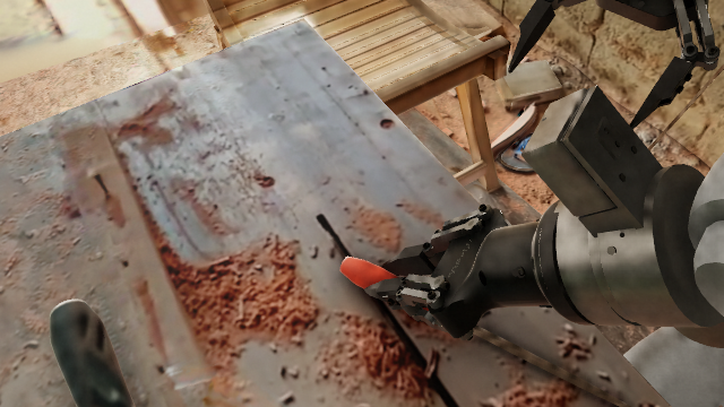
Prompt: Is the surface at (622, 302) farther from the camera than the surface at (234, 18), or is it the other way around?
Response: surface at (234, 18)

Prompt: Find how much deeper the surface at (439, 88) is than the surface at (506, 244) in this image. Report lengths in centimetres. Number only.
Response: 92.9

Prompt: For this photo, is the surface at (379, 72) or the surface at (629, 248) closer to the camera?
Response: surface at (629, 248)

